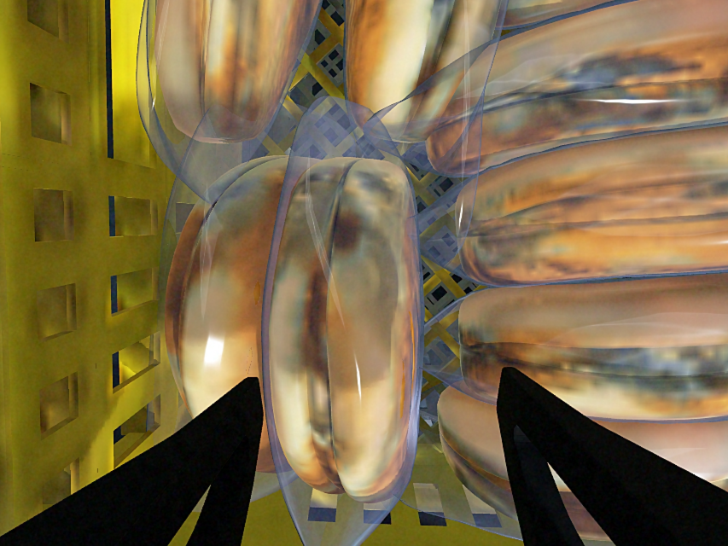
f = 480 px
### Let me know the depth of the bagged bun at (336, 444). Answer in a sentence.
From the lens, the bagged bun at (336, 444) is about 158 millimetres away.

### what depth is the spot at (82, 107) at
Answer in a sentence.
Along the camera's viewing axis, the spot at (82, 107) is 133 millimetres out.

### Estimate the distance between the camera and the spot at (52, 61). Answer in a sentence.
From the viewpoint of this photo, the spot at (52, 61) is 121 millimetres away.

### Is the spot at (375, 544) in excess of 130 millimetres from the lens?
yep

